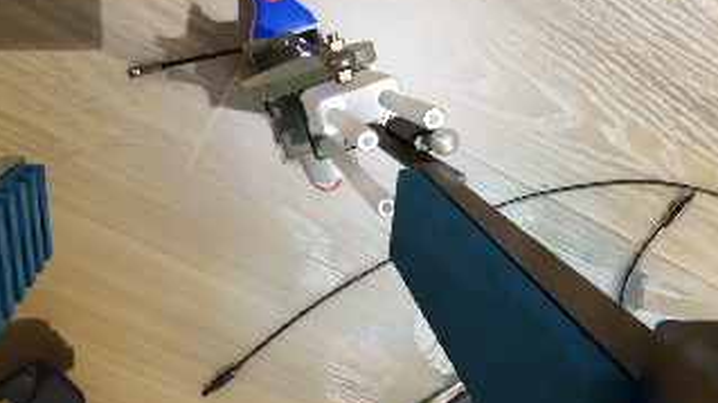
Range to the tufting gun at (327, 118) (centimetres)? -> 21.5
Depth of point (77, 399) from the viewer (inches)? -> 14.7
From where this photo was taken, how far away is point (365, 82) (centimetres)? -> 22.0
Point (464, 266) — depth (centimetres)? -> 6.6
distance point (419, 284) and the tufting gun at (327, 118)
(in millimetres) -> 144
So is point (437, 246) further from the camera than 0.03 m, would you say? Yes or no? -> Yes.
